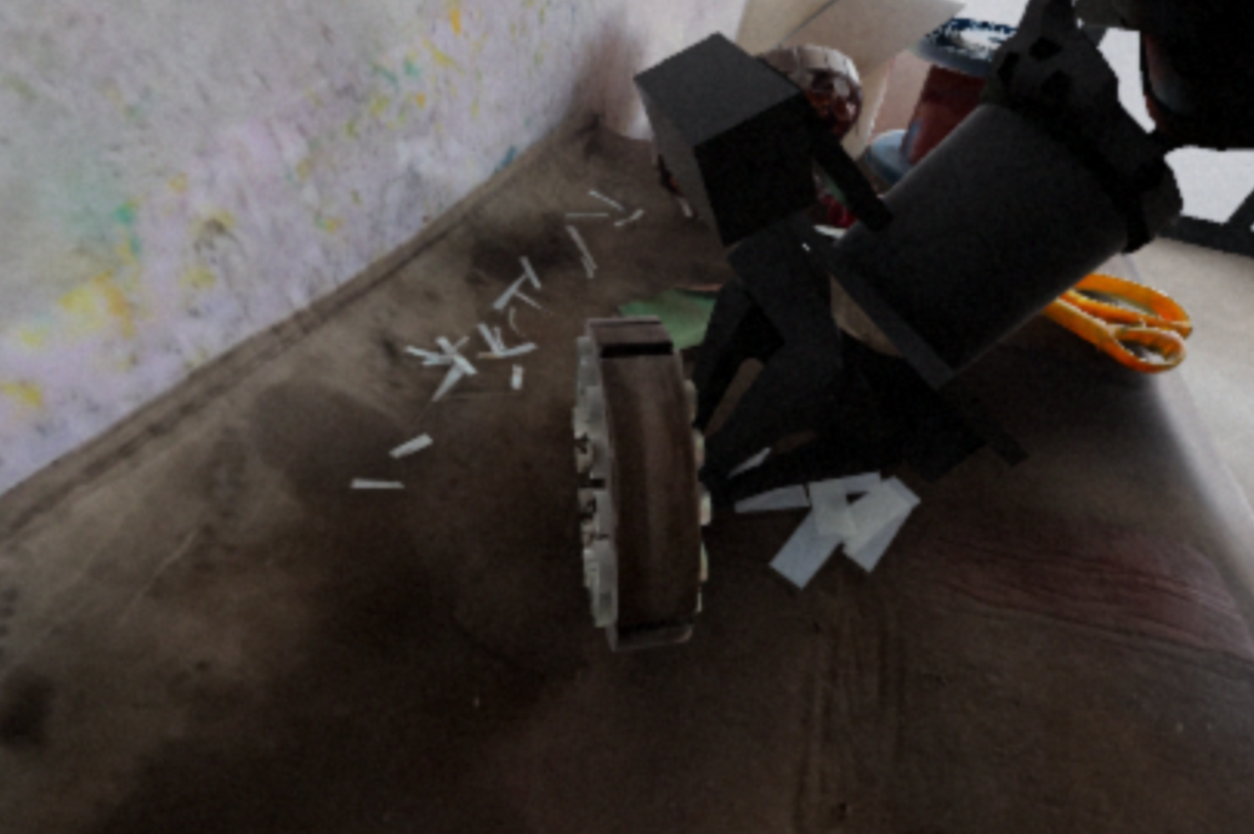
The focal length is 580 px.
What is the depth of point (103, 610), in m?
0.17
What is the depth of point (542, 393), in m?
0.26
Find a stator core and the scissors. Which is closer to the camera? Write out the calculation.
Stator core: at (659, 514), depth: about 12.8 cm
Scissors: at (1150, 325), depth: about 32.6 cm
Comparison: 12.8 < 32.6
Closer: stator core
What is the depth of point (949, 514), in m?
0.23
